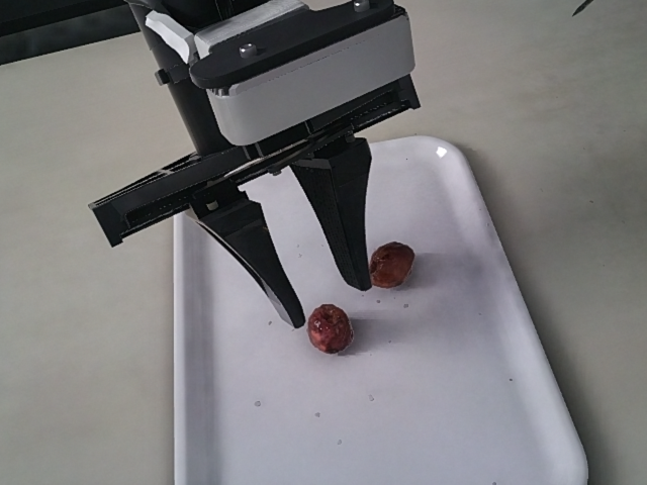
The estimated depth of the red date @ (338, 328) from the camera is 35.3 centimeters.
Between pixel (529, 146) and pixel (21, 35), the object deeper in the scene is pixel (21, 35).
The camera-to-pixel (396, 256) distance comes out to 37.4 centimeters.
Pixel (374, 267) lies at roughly 38.4 centimeters from the camera.
